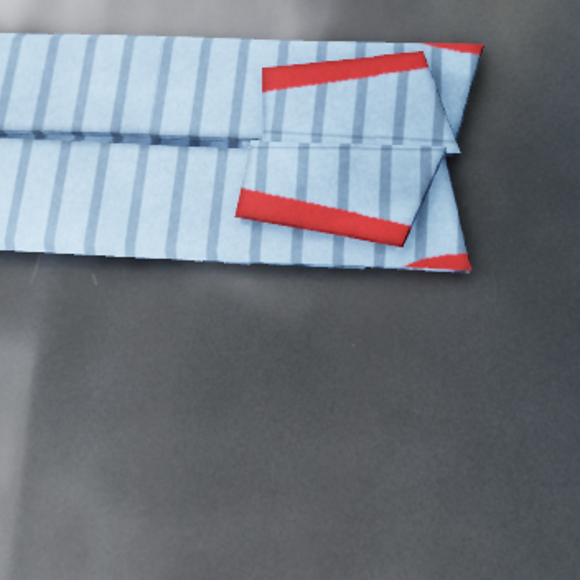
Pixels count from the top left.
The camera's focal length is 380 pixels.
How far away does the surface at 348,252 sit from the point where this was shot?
24.3 centimetres.
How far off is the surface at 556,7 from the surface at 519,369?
25.9 centimetres.
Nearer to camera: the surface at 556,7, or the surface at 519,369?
The surface at 519,369.
